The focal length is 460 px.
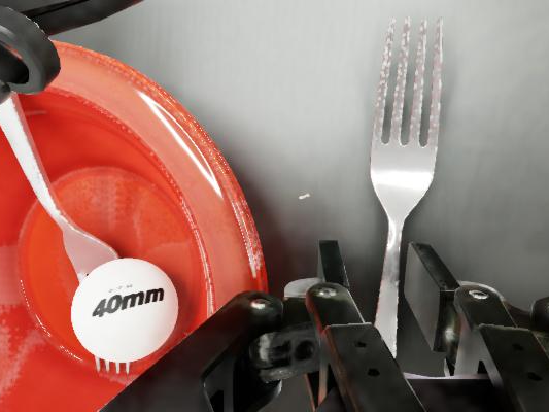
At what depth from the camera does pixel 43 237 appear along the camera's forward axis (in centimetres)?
21.7

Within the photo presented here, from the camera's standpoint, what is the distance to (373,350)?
9.4 centimetres

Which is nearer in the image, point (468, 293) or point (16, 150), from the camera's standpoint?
point (468, 293)

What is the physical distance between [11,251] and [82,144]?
0.072m

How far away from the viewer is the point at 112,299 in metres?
0.165

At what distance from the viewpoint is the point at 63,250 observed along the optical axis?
0.214 m

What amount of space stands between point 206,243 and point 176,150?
30mm

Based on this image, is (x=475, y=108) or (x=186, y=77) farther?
(x=186, y=77)

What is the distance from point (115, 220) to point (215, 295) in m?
0.085

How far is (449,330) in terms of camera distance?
133mm

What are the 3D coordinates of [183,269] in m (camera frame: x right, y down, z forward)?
(-0.039, 0.027, 0.199)

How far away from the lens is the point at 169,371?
3.69 inches

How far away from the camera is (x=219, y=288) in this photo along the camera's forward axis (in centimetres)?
14.1

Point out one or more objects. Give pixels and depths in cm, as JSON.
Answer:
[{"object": "silver fork", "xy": [75, 238], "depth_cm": 19.0}, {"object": "silver utensil", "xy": [393, 172], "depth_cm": 17.7}, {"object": "white ball", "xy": [136, 298], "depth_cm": 16.7}]

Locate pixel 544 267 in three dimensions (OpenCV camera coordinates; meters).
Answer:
(0.099, 0.023, 0.168)

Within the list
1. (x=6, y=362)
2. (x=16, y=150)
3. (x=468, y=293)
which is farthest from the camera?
(x=6, y=362)

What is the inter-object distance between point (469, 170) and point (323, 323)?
9.7 centimetres

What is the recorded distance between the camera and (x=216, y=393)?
0.338 ft
